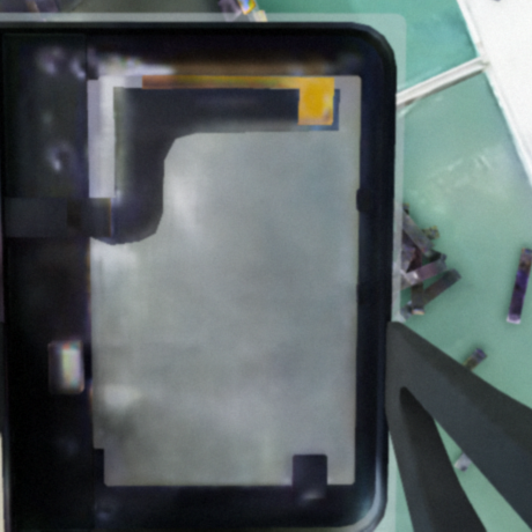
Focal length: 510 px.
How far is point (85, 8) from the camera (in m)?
0.191
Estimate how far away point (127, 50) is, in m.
0.117
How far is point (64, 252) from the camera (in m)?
0.119
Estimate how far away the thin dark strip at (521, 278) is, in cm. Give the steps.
Actual span ≈ 4.3 cm
Opposite edges: (512, 322), (528, 248)
Span in the image = √((528 - 512)² + (322 - 248)²) = 76 px
Depth = focal length × actual span / span in the image = 510 × 4.3 / 76 = 28.9 cm
